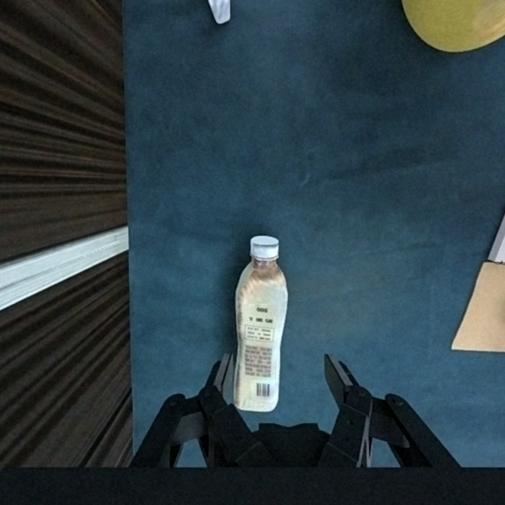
How far must the end effector travel sideways and vertically to aim directly at the spot at (280, 302)?
[A] 0.4 cm to the right; 4.3 cm up
[B] 0.4 cm to the right; 4.3 cm down
Answer: [A]
whats the distance gripper tips -> the beige drink bottle near (263, 347)
[A] 4.8 cm
[B] 3.4 cm
Answer: [A]
I need the distance from the fingertips to the spot at (500, 335).
[A] 34.3 cm
[B] 134.7 cm
[C] 68.0 cm
[D] 17.3 cm
Answer: [A]
What is the remaining forward travel for the fingers to reach the spot at (280, 302)?
[A] 3.5 cm
[B] 2.4 cm
Answer: [B]
